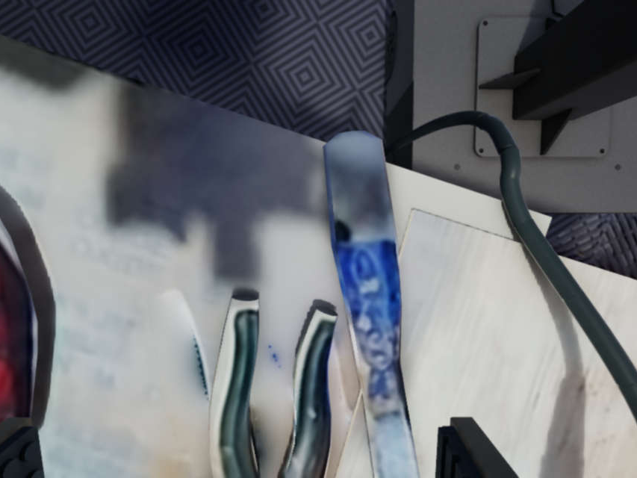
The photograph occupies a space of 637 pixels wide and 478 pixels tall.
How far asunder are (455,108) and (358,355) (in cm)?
59.8

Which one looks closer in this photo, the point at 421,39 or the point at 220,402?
the point at 220,402

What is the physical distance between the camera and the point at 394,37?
786 millimetres

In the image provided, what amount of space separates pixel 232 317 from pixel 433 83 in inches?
24.49

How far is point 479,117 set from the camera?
0.749ft

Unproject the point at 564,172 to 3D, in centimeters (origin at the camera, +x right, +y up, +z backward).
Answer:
(48.2, 12.9, -64.2)

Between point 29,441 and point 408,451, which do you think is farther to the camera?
point 408,451

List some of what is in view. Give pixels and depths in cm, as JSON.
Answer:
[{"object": "blue scraper", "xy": [368, 294], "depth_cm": 18.2}, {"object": "green handled pliers", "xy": [234, 382], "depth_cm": 18.6}, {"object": "dark hose", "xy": [529, 233], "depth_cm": 18.1}]

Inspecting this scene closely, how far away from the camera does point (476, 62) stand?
2.052 ft

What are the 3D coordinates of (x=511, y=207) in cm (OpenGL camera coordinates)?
(11.0, 1.8, -18.7)

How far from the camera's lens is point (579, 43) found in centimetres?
46.4

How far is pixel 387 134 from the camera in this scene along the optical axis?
33.85 inches

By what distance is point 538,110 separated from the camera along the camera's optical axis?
57.0 centimetres

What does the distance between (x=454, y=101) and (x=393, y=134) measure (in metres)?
0.174

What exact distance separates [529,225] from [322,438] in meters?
0.168

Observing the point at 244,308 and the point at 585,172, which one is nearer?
the point at 244,308

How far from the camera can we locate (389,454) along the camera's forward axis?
0.189 meters

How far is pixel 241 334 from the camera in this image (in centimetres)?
18.4
